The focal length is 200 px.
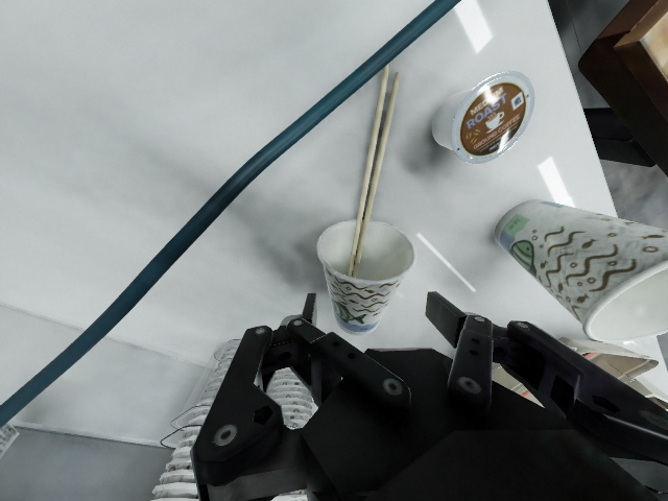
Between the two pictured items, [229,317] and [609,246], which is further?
[229,317]

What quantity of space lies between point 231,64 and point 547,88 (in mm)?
243

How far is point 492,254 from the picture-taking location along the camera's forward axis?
247 mm

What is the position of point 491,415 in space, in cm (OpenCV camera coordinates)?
(4.9, 5.2, 6.2)

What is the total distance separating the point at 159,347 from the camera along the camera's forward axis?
33.2cm

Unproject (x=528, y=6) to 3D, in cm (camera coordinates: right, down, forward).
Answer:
(13.0, -16.3, 13.3)

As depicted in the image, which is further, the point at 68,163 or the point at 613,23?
the point at 613,23

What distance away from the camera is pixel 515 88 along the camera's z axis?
12.0 centimetres

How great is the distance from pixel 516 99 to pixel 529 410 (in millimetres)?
163

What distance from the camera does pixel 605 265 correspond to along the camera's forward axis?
13.2 centimetres

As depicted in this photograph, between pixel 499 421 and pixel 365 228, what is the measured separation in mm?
168

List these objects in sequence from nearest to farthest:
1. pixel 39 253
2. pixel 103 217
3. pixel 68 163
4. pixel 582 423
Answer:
pixel 582 423, pixel 68 163, pixel 103 217, pixel 39 253

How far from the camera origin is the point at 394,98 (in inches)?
6.03

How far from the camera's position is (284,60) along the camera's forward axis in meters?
0.144

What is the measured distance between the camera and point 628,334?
15.4 cm

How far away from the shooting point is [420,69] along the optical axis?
0.149m

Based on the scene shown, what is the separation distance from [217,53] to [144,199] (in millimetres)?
148
